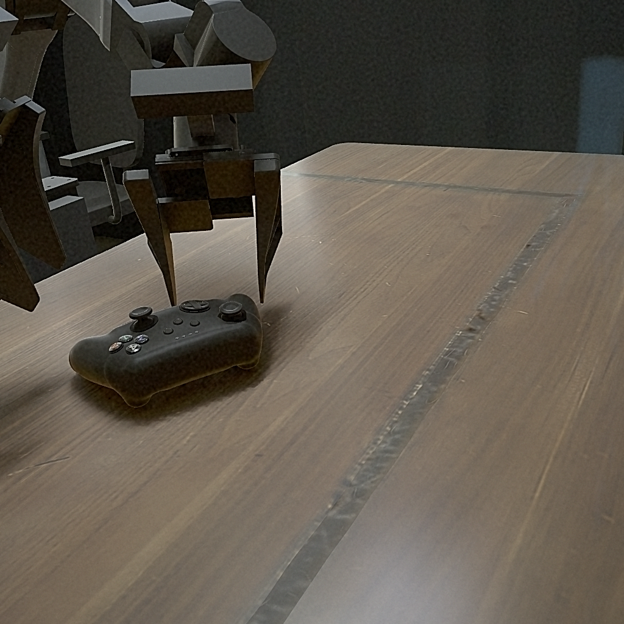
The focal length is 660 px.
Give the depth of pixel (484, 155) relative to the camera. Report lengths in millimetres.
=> 1046 mm.
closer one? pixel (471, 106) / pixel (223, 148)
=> Pixel (223, 148).
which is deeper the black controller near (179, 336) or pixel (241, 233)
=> Pixel (241, 233).
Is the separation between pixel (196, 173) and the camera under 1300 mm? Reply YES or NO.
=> YES.
